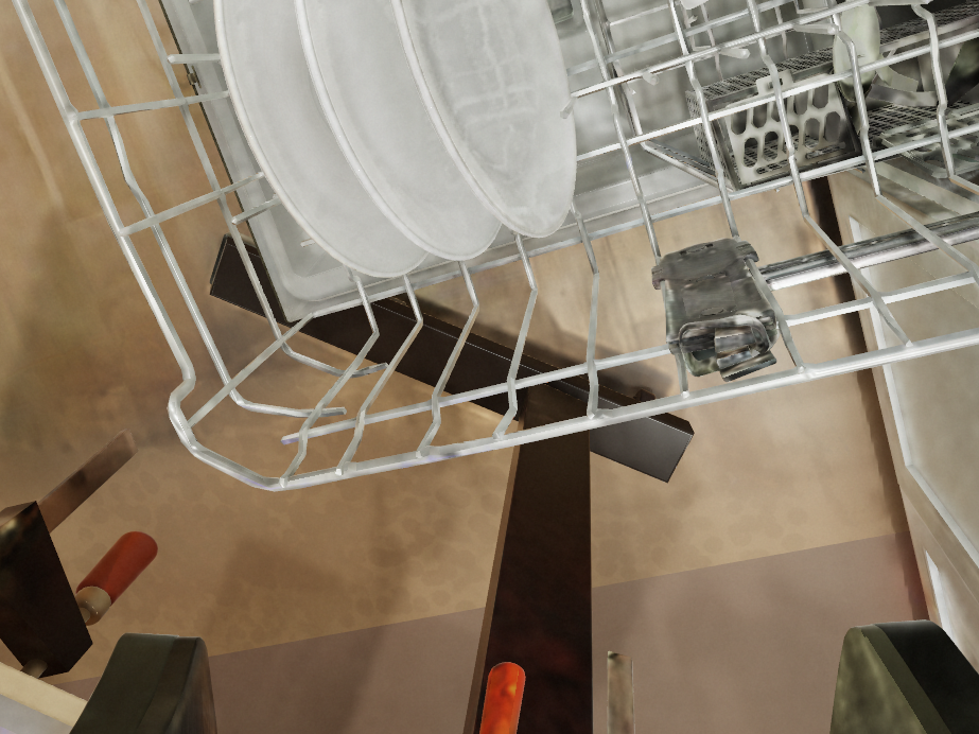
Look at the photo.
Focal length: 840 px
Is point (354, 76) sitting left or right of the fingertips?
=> Left
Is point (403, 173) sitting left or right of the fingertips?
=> Left
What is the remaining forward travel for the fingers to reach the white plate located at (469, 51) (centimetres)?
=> Approximately 35.0 cm
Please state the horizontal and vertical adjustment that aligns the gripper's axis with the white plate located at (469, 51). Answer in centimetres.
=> 0.1 cm to the left and 4.5 cm up
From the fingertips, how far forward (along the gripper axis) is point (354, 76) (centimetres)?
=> Approximately 32.5 cm
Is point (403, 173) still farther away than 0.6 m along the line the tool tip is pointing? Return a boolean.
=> False
